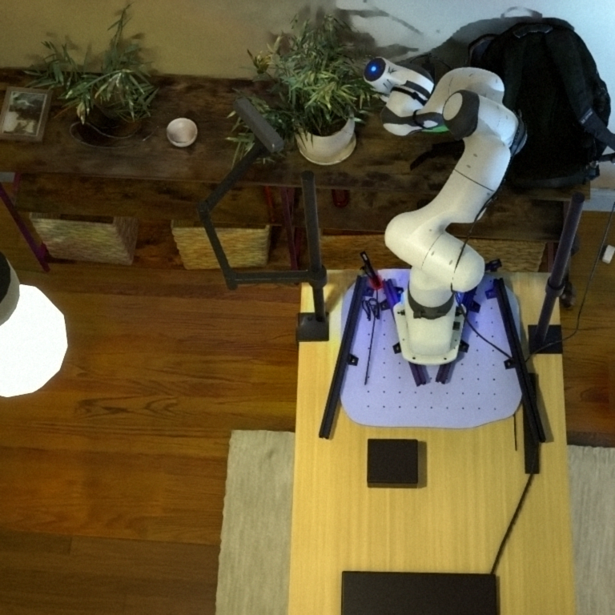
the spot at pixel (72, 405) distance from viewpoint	13.8 feet
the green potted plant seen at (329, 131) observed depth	11.6 feet
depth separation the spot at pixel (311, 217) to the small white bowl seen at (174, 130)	3.1 feet
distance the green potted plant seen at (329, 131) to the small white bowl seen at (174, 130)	1.6 feet
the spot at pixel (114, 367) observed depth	14.0 feet
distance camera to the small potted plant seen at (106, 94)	11.2 feet
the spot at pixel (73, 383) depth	13.9 feet
